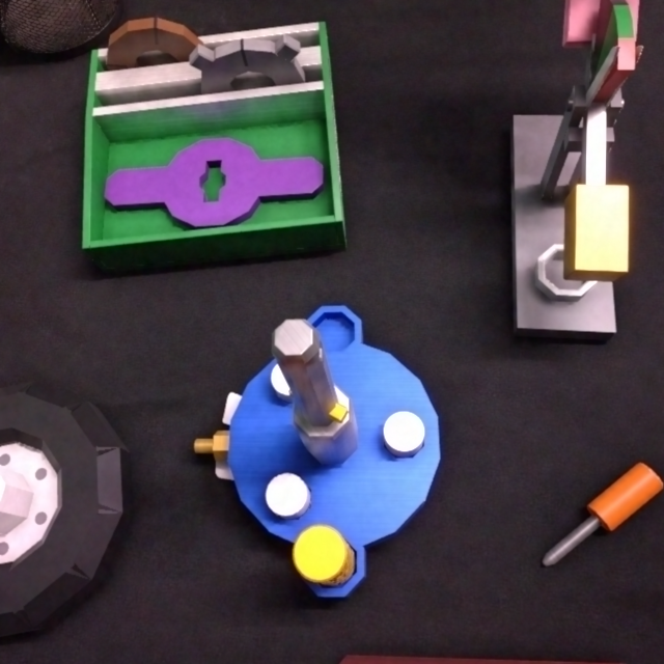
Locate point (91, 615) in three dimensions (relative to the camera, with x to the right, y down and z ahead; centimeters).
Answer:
(-11.3, 13.4, 31.0)

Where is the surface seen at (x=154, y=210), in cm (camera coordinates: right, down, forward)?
(-10.1, -6.9, 37.4)

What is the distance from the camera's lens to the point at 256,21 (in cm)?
44.5

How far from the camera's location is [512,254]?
36.2 cm

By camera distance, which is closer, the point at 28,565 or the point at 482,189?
the point at 28,565

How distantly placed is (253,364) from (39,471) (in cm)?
11.6

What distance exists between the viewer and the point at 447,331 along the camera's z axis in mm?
348

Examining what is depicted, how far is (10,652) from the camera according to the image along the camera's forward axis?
1.008ft

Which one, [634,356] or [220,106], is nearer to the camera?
[634,356]

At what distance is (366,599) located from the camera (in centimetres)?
30.2

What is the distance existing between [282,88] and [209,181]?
6.6 cm

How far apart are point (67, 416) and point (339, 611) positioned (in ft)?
0.52

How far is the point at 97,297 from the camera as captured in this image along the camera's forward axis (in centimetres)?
37.5

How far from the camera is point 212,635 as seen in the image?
0.30m

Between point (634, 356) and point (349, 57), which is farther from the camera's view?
point (349, 57)

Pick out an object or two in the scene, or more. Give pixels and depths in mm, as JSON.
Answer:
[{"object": "brown disc", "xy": [167, 33], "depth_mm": 367}, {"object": "grey stand", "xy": [560, 204], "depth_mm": 357}, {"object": "purple plate", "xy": [245, 195], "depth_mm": 364}, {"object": "spring", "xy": [314, 563], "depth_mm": 239}, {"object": "flat rotor", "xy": [215, 78], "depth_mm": 365}]

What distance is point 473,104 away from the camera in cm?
40.3

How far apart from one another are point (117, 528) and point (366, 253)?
0.627 feet
